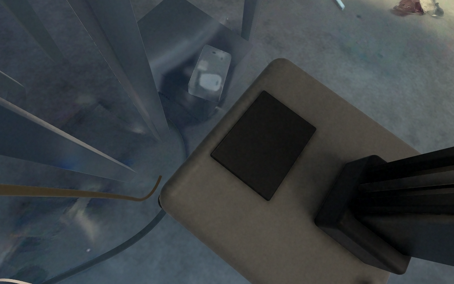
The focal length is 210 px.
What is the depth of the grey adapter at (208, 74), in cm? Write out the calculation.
Real size ~ 13.3 cm
Edges: (201, 98), (217, 48)
Size in pixels = sqrt((217 - 201)**2 + (98 - 48)**2) = 52 px
Depth = focal length * real size / size in pixels = 210 * 13.3 / 52 = 53.7 cm
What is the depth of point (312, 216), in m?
0.425
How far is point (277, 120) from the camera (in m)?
0.470
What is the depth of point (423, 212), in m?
0.242
